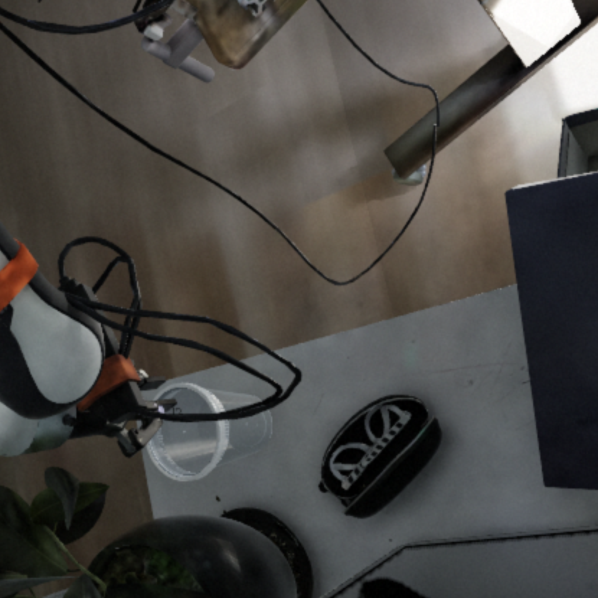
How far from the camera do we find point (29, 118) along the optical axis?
83.49 inches

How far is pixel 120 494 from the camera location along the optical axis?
1856 mm

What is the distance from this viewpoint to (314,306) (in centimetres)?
160.4

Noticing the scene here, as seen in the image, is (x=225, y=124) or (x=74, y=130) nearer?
(x=225, y=124)

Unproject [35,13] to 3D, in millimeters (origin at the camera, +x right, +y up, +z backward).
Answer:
(-767, 812, -2130)

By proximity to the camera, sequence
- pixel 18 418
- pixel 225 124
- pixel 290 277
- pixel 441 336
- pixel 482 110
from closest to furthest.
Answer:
pixel 18 418, pixel 441 336, pixel 482 110, pixel 290 277, pixel 225 124

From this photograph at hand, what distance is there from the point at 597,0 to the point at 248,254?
0.83m

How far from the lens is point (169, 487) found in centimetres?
100.7

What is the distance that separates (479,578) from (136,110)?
1.62m

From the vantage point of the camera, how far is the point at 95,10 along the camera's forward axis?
200.6 centimetres

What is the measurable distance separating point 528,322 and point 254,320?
3.603 feet

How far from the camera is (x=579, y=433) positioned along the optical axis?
0.62 m

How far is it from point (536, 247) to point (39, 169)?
1.79m

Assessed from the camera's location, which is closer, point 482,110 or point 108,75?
point 482,110

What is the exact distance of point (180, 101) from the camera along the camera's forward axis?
1.84 m

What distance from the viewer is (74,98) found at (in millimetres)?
2030

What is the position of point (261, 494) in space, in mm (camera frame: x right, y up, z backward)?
(-51, -266, -928)
